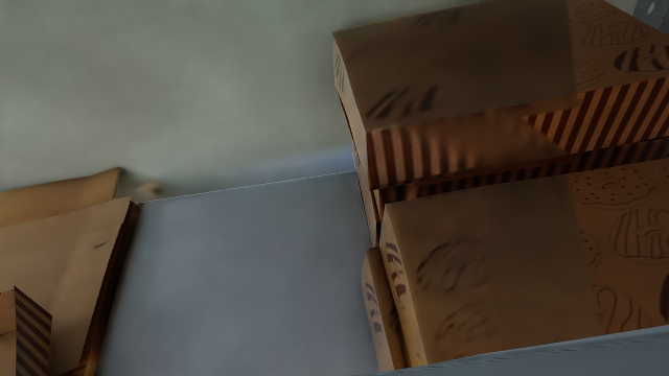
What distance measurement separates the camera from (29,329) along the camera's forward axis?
1.062 feet

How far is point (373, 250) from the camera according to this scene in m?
0.34

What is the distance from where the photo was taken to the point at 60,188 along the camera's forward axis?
0.55 metres

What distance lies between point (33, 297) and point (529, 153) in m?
0.51

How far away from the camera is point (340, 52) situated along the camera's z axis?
37.0 centimetres

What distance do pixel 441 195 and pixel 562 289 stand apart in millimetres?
100

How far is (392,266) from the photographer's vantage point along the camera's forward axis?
0.30 meters

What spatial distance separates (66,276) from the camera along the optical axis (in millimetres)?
427

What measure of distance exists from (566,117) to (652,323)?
14.9cm

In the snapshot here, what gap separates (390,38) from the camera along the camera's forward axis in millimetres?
373

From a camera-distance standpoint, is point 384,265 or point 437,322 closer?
point 437,322

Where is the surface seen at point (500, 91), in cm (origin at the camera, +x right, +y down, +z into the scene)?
(12.4, -7.2, 29.1)

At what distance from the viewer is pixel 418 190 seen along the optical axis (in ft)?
1.11

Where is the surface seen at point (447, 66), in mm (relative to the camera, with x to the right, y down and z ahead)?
(95, -102, 326)

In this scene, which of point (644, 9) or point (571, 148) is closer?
point (571, 148)

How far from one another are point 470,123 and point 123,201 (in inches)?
17.18

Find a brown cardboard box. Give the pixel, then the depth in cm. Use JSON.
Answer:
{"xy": [395, 91], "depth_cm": 31.0}

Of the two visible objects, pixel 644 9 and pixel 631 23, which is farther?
pixel 644 9
